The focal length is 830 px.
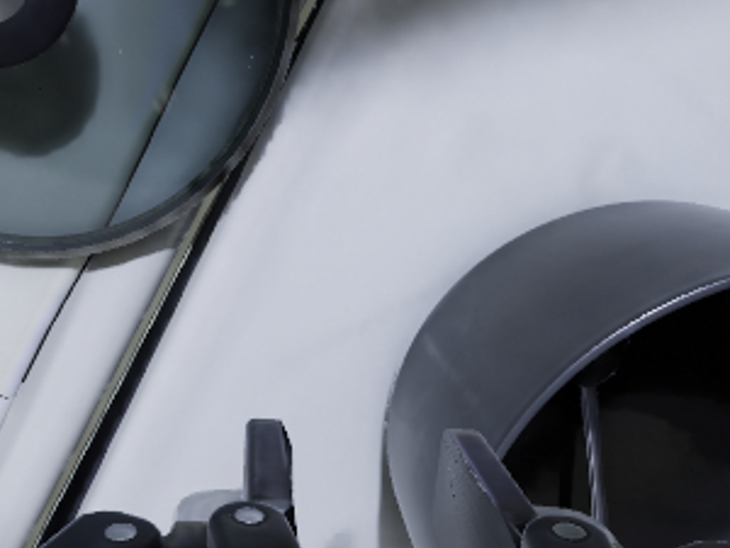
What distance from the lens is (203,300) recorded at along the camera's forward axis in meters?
0.326

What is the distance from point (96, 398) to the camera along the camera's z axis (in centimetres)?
33.3

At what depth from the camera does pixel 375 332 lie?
33.7 centimetres

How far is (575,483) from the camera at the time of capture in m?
0.364

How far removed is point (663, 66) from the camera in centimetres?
33.0

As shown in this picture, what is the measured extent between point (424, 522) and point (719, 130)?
0.607ft

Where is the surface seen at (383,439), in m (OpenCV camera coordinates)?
(0.007, 0.069, 0.349)

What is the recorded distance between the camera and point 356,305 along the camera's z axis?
33.3cm

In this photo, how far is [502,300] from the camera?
0.925 feet

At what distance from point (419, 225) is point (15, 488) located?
7.88 inches

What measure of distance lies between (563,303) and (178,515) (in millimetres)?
157

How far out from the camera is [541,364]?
0.775 ft

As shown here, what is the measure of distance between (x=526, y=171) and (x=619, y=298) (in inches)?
4.05

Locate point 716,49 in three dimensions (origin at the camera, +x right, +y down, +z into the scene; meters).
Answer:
(0.122, -0.079, 0.332)

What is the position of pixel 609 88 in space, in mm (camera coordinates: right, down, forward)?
(86, -66, 329)

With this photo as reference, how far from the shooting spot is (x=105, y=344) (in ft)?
1.056
